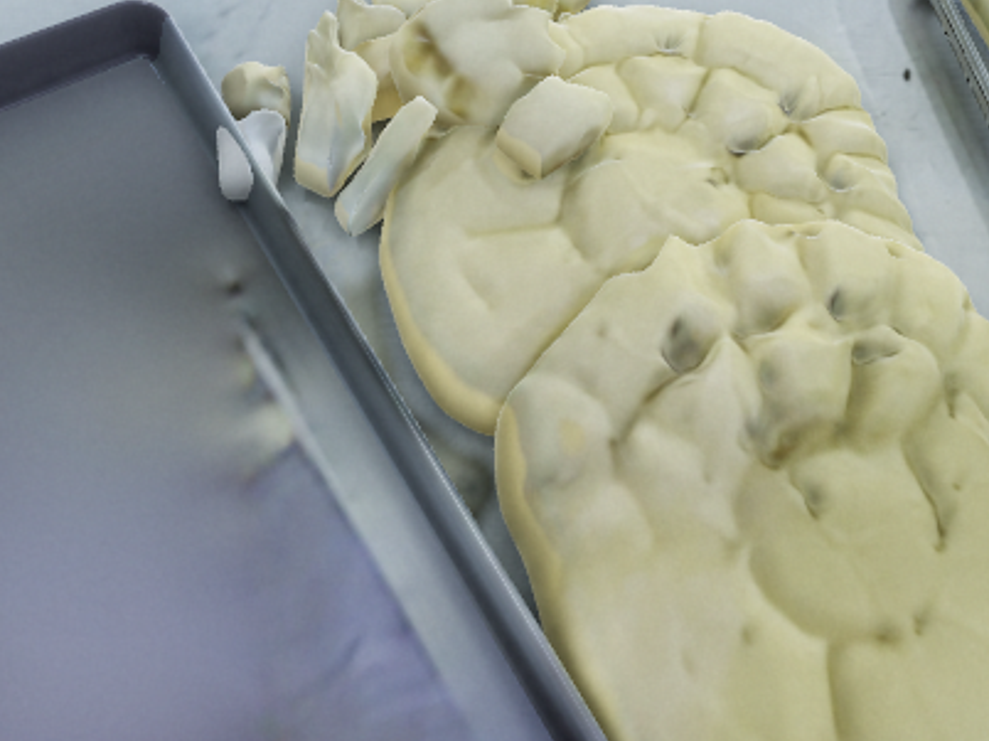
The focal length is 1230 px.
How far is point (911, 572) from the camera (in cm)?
63.1
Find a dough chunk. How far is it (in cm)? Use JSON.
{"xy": [328, 121], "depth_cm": 77.2}
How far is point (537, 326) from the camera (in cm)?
71.1
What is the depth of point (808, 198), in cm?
76.1
